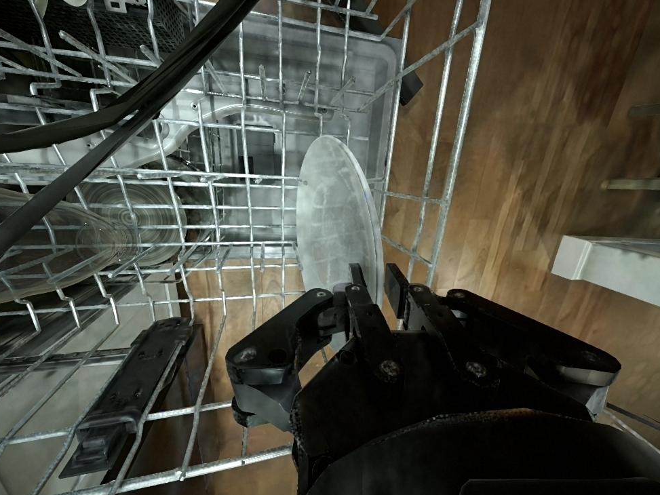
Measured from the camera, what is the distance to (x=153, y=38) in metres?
0.230

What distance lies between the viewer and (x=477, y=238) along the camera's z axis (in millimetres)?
1104

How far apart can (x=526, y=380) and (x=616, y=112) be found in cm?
167.4

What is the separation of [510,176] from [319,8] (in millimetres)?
1122

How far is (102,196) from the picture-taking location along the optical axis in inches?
16.11

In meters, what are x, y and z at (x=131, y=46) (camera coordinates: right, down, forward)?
(-0.398, -0.404, 0.475)

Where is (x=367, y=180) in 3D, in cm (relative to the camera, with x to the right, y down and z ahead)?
(4.0, -7.0, 24.9)

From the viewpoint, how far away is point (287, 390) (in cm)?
7.5

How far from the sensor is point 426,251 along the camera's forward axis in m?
1.069

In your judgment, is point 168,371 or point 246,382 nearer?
point 246,382

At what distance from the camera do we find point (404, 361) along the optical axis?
0.081 metres

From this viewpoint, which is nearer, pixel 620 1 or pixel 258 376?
pixel 258 376

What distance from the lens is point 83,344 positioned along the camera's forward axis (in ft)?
1.300

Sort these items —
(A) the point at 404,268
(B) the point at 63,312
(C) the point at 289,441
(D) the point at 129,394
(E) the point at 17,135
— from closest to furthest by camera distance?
(E) the point at 17,135 < (D) the point at 129,394 < (B) the point at 63,312 < (A) the point at 404,268 < (C) the point at 289,441

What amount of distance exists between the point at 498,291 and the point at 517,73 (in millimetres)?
962

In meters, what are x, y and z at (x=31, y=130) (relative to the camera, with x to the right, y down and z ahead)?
(-0.083, -0.033, 0.065)

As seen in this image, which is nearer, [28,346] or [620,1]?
[28,346]

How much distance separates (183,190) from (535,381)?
0.527 meters

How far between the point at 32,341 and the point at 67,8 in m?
0.508

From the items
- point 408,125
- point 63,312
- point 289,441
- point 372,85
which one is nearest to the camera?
point 63,312

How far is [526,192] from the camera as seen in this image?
1084 millimetres

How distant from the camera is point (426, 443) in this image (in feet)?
0.117

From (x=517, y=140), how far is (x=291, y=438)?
1782 mm
